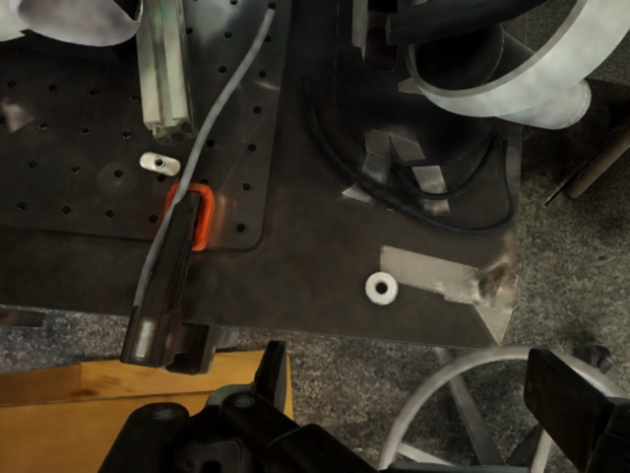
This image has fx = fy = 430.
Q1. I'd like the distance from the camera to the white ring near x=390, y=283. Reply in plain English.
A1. The depth is 25.8 centimetres.

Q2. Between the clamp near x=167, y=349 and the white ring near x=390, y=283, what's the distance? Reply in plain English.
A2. Approximately 12.9 centimetres.

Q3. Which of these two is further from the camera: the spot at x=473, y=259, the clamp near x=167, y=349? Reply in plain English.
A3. The spot at x=473, y=259, I'd say.

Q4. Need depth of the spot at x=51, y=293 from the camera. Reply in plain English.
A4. It's about 25.3 centimetres away.

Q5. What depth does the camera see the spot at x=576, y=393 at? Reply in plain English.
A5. 12.4 centimetres or so.

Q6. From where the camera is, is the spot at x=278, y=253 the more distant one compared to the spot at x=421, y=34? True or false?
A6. true

